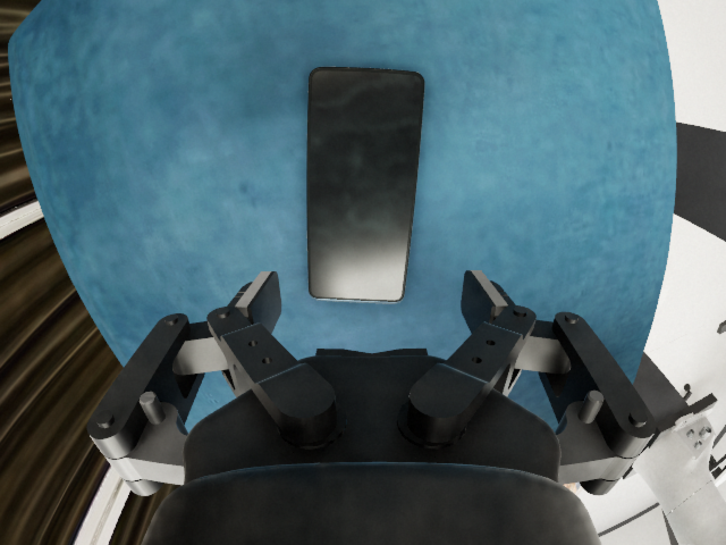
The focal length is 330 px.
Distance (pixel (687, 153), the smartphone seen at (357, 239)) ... 48.9 centimetres
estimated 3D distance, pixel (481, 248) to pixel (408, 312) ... 7.6 centimetres
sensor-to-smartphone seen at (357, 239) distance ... 22.2 centimetres
